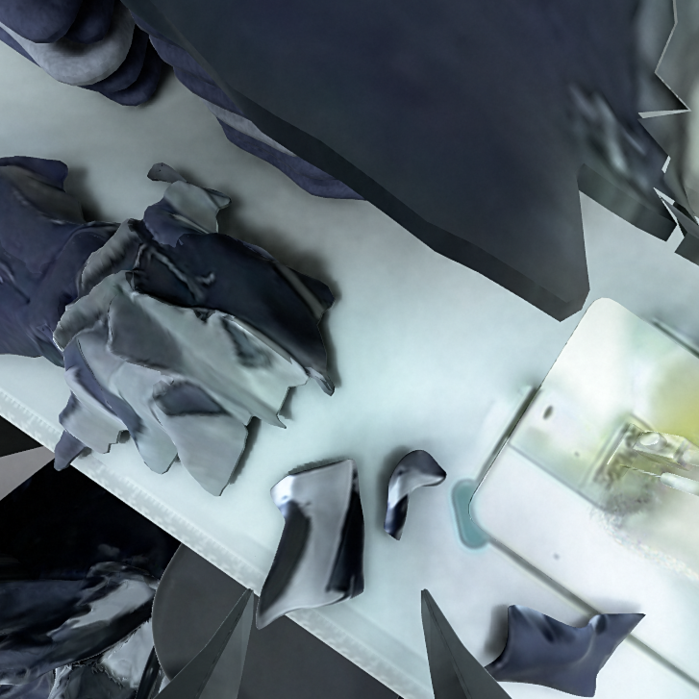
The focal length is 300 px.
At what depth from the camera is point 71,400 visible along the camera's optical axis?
14.2 centimetres

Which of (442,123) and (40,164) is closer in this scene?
(442,123)

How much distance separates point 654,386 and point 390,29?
10.39 inches

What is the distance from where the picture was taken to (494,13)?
33mm

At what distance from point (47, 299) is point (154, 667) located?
635 millimetres

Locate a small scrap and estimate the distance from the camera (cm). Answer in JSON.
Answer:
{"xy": [420, 469], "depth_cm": 16.8}

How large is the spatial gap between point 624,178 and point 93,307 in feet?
0.577

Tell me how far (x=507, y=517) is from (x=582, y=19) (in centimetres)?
21.6

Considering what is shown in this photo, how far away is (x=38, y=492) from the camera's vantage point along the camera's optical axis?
53.2cm

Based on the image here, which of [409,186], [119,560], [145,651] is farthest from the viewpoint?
[119,560]

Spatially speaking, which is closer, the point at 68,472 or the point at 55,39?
the point at 55,39

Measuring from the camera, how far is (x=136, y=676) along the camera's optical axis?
0.464 metres

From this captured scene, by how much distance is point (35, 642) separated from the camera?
394 mm

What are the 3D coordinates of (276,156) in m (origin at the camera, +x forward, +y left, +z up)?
(0.173, 0.043, 0.111)

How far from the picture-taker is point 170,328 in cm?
13.2

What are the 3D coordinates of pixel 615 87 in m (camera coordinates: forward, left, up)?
(0.044, -0.039, 0.038)

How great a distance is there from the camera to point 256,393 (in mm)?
155

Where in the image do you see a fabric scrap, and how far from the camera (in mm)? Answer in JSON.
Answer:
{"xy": [317, 511], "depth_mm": 172}

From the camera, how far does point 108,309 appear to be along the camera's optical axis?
5.19 inches
